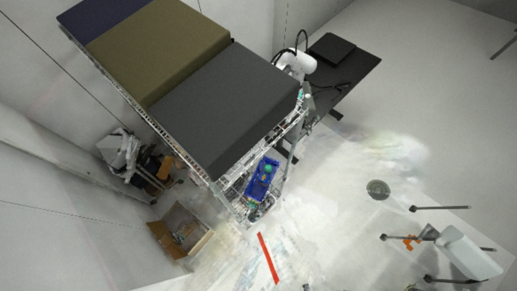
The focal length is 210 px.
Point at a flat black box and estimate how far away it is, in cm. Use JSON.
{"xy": [328, 46], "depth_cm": 197.1}
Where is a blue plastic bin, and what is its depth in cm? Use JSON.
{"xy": [252, 188], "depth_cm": 162.5}
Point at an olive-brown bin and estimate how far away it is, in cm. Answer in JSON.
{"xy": [132, 56], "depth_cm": 84.2}
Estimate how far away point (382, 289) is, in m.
1.884
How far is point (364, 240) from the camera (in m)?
2.048
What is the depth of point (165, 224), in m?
2.067
